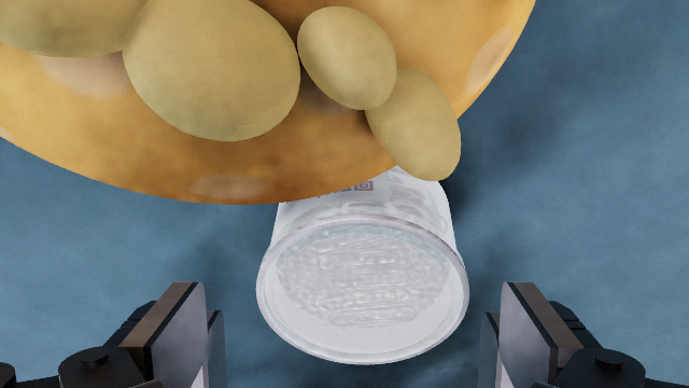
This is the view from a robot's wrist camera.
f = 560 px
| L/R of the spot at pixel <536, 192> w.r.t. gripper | Right. |
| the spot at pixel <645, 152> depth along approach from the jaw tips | 3 cm. |
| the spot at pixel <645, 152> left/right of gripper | Right. |
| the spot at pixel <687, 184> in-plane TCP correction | 10 cm to the right, then 3 cm up. |
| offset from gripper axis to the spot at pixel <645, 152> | 9 cm to the right, then 4 cm up. |
